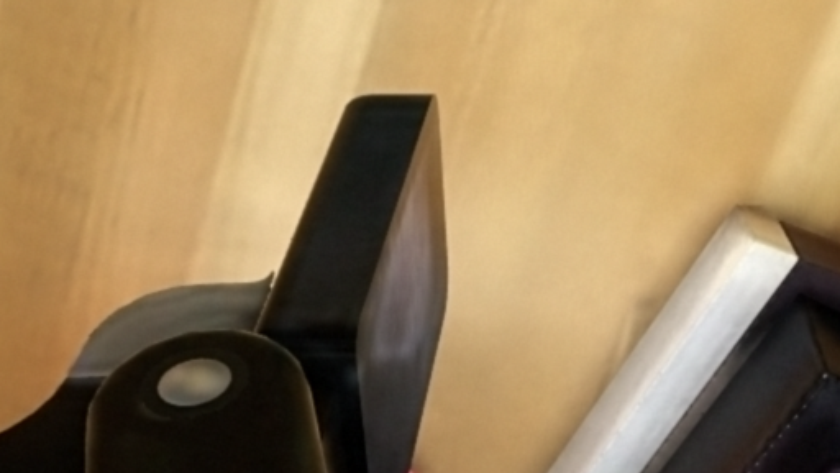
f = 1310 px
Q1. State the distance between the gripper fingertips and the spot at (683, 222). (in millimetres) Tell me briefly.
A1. 224 millimeters away.

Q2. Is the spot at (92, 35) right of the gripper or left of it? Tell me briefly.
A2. Easy: left.

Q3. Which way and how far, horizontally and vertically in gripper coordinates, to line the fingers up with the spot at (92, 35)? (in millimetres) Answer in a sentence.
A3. Move 125 millimeters to the left and 58 millimeters down.

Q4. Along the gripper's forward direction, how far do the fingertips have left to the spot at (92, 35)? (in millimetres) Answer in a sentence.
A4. That'd be 167 millimeters.

